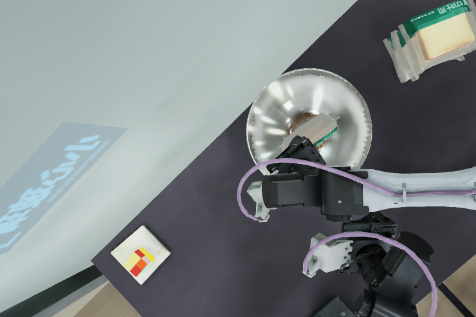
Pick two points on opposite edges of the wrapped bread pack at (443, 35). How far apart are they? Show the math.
Physical size ≈ 10.2 cm
Edge pixels: (433, 9), (451, 53)
Apparent size = √((451 − 433)² + (53 − 9)²) = 48 px
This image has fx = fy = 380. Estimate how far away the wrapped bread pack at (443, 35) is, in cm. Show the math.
Depth = focal length × physical size ÷ apparent size = 380 × 10.2 ÷ 48 = 80.7 cm
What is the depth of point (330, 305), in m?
0.974
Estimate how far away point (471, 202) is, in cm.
53.4
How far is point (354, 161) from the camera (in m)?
0.895
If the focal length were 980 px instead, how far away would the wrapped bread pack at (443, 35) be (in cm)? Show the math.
Depth = focal length × physical size ÷ apparent size = 980 × 10.2 ÷ 48 = 208.2 cm
